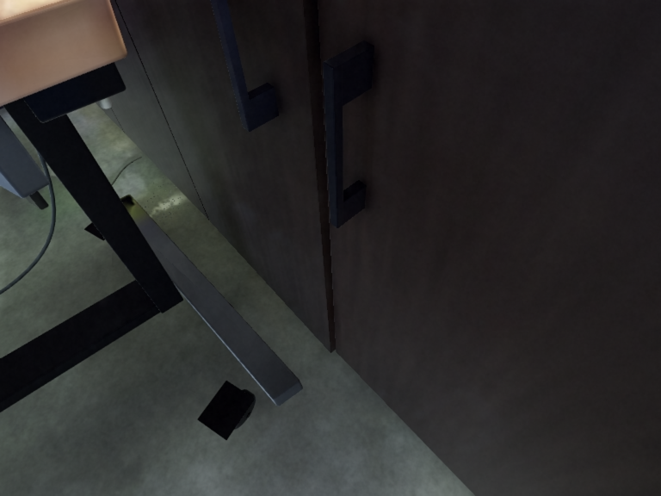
Find the difference in distance from the camera, the surface at column 35, row 145 versus the surface at column 341, row 35. Use meters. Tell me briefly.
Around 0.201 m deeper.
what is distance of the surface at column 283, row 268 to the camera
Use meters. Tell me briefly.
The depth is 0.689 m.
How far is the surface at column 489, row 280 from me, looking through this camera? Use meters. Tell me briefly.
0.305 m, roughly.
How far is the surface at column 349, row 303 from me, looking through this camera? Use meters. Tell me briefly.
Estimated at 0.564 m.
Which is farther from the spot the photo was taken from, the surface at column 100, row 21 or the surface at column 197, row 458? Tell me briefly.
The surface at column 197, row 458 sits farther back.
